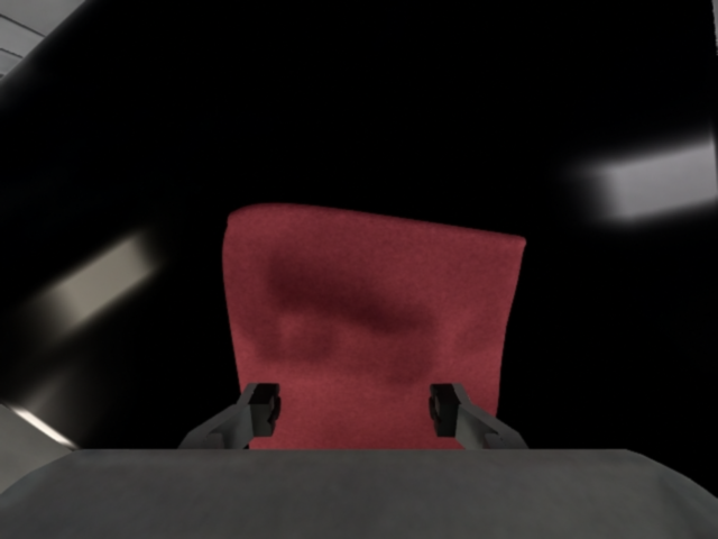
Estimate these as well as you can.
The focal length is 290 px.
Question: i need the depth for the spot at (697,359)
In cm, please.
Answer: 18.1 cm

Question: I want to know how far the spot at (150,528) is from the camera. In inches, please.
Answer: 2.9 in

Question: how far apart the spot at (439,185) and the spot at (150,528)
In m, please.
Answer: 0.159 m

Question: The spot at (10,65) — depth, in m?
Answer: 0.230 m

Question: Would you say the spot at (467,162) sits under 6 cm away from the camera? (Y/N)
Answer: N

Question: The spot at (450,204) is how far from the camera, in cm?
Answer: 15.1 cm

